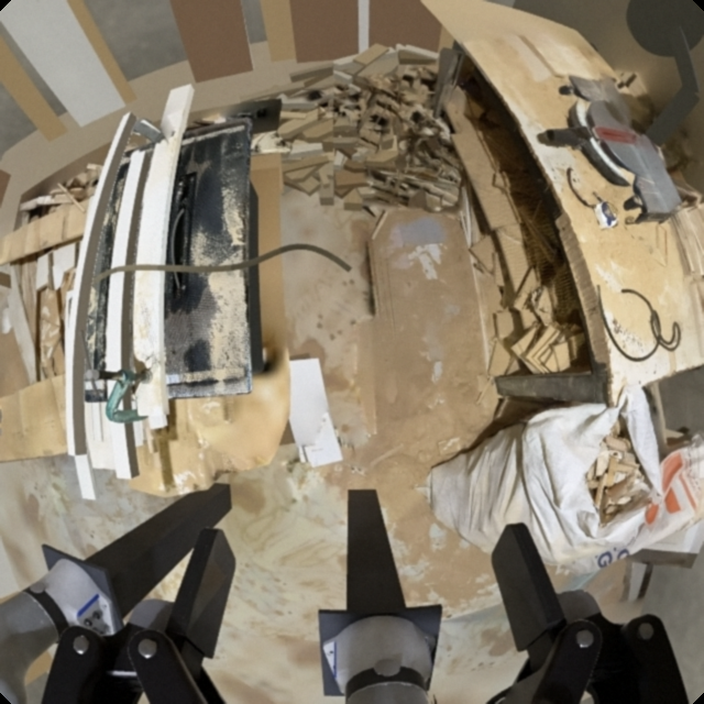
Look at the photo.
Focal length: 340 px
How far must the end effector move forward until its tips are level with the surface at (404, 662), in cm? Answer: About 5.5 centimetres
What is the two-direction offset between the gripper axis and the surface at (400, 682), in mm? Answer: Right 58 millimetres / down 405 millimetres
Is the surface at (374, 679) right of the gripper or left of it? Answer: Right
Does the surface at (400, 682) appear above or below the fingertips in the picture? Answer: Below
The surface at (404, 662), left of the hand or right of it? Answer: Right
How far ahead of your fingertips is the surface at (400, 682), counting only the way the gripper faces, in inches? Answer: About 0.8 inches
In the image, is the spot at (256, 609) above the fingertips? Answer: No
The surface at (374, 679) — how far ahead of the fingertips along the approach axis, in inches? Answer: About 1.1 inches
